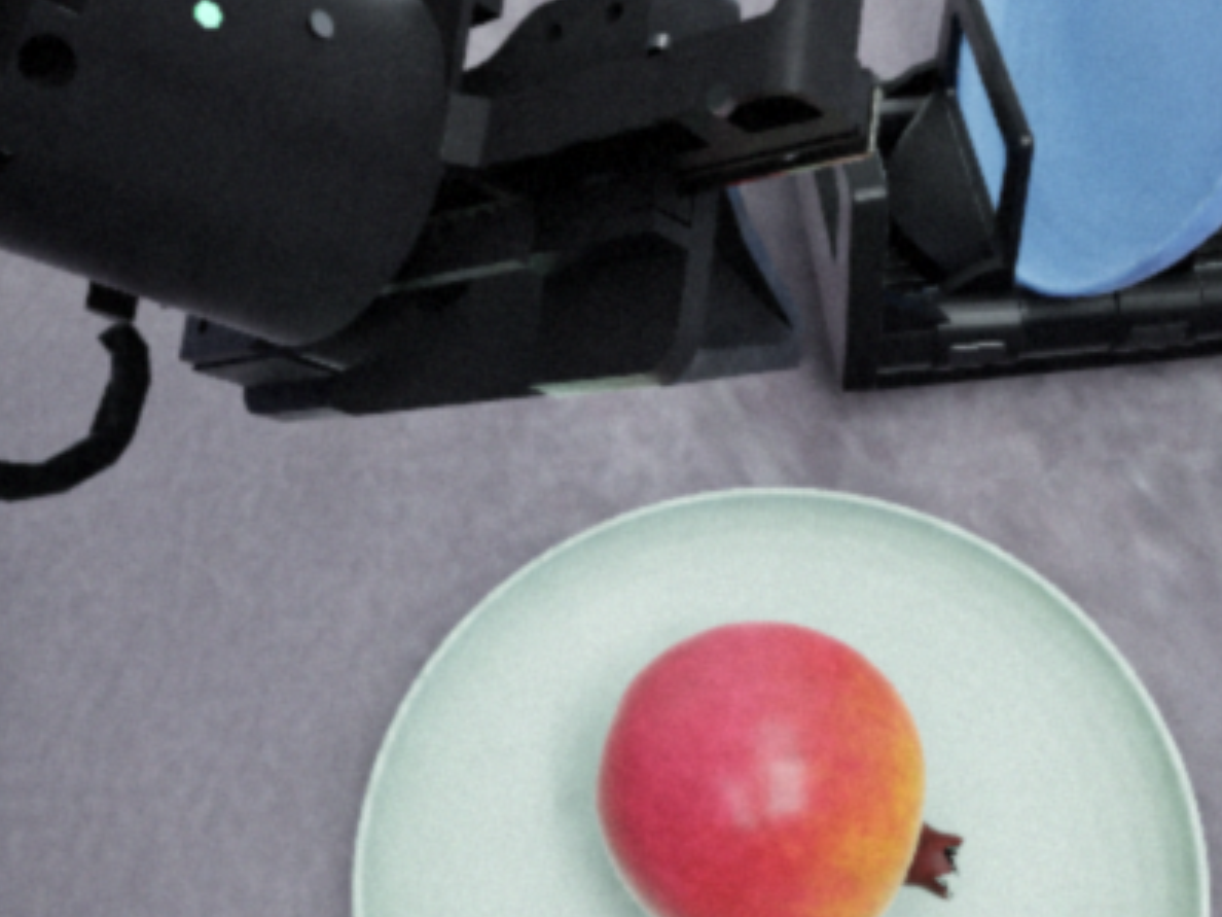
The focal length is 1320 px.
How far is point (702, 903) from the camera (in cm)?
27.3
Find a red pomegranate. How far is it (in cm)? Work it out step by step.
Position in the image: (735, 844)
Endpoints: (607, 856), (919, 732)
Apparent size = sqrt((919 - 607)^2 + (856 - 732)^2) = 336 px
Actual size ≈ 7.3 cm
Distance from the camera = focal length * actual size / apparent size = 1320 * 7.3 / 336 = 28.7 cm
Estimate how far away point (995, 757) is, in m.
0.351
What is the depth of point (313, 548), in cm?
40.6
